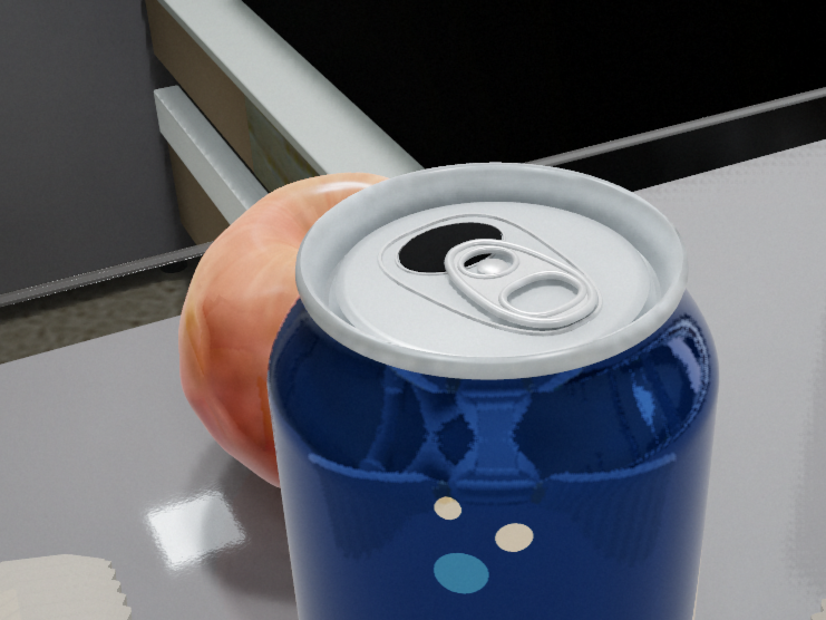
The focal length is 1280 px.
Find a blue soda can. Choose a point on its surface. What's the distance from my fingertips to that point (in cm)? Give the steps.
Where the fingertips would meet: pixel (486, 591), depth ≈ 20.4 cm
Blue soda can: pixel (514, 477), depth ≈ 16.1 cm
Forward = object depth − fingertip depth = 16.1 − 20.4 = -4.3 cm
Right of the fingertips ≈ 0.5 cm
Down from the fingertips ≈ -2.3 cm
Total distance = √(forward² + right² + down²) = √((-4.3)² + 0.5² + (-2.3)²) = 4.9 cm
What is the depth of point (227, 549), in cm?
30.4
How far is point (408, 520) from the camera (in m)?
0.17
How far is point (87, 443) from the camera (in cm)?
33.7
